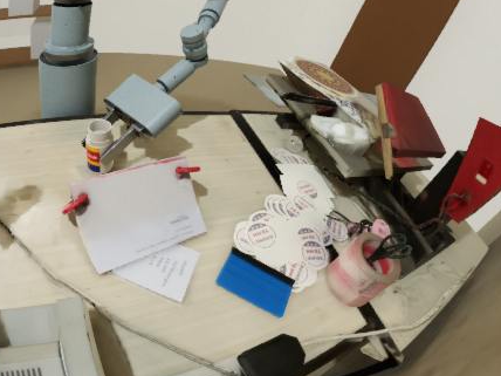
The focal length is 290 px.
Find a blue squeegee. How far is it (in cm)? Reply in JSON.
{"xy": [245, 280], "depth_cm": 49.5}
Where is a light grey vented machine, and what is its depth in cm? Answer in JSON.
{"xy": [23, 343], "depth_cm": 24.7}
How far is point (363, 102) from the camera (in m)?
0.830
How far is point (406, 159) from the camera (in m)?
0.819
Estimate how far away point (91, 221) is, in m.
0.418
